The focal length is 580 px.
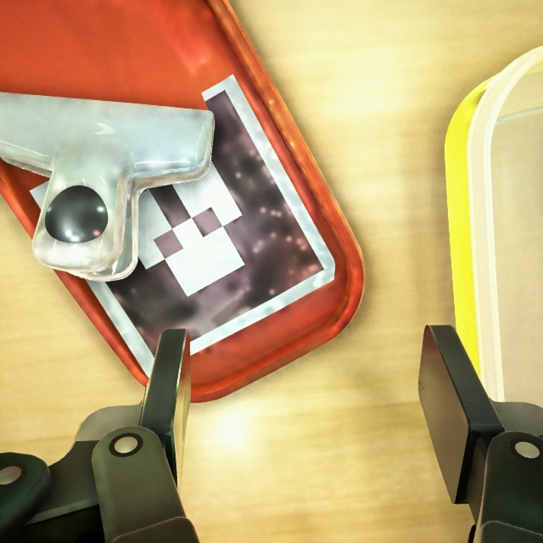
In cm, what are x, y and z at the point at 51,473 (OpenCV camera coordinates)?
(-3.8, 3.5, 10.1)

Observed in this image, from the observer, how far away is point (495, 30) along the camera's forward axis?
23.5cm

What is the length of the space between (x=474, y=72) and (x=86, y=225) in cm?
16.5

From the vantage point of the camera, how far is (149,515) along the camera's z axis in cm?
8.6

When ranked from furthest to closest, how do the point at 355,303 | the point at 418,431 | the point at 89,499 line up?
the point at 418,431
the point at 355,303
the point at 89,499

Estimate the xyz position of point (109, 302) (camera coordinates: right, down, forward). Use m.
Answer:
(-0.070, 0.013, 0.252)

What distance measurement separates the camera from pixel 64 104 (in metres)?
0.23

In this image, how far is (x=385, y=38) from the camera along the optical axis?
0.771 ft

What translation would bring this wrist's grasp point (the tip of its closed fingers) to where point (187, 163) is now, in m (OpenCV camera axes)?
(-0.042, -0.062, 0.075)

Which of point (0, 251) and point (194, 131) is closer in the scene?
point (194, 131)

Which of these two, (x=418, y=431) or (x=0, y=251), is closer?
(x=0, y=251)

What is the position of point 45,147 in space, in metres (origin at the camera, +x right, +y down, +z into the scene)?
(-0.086, -0.047, 0.221)

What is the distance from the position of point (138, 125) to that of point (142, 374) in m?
0.11

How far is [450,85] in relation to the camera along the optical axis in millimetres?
239

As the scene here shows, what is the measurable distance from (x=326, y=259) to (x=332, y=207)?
24 millimetres

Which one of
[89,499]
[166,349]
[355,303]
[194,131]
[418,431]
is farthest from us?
[418,431]

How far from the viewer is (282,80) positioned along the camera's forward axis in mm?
239

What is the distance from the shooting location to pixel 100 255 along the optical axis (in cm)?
20.5

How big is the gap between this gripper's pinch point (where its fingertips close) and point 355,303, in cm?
10.3

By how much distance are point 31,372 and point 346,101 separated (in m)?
0.18

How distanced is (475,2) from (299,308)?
0.14 metres

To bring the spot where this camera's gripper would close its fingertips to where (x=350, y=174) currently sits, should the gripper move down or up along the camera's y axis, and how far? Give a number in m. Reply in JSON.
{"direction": "up", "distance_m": 0.062}

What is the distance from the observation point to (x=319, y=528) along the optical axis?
0.940 feet

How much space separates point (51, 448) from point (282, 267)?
0.14 metres

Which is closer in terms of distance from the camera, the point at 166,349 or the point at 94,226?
the point at 166,349

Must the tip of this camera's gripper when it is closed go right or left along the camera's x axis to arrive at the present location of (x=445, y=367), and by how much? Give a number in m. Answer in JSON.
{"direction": "right", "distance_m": 0.028}

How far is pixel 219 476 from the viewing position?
280mm
